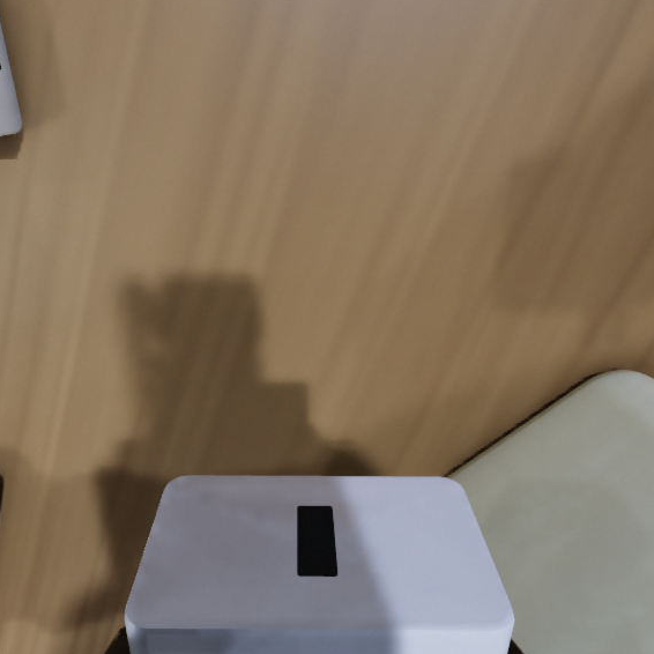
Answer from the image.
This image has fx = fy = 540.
Distance between point (533, 401) and point (497, 628) please
1: 20.0 centimeters
2: 31.5 centimeters
=> 1
Say which is nearer to the lens: point (459, 5) or point (533, 401).
1: point (459, 5)
2: point (533, 401)
=> 1
Depth to point (530, 400), please.
1: 25.1 centimeters
2: 50.6 centimeters
=> 1
For this image, determine the depth of point (408, 5).
1: 18.2 centimeters
2: 26.2 centimeters
=> 1
More than 4 centimeters between the camera and point (497, 628)?
1: No
2: Yes
=> 2
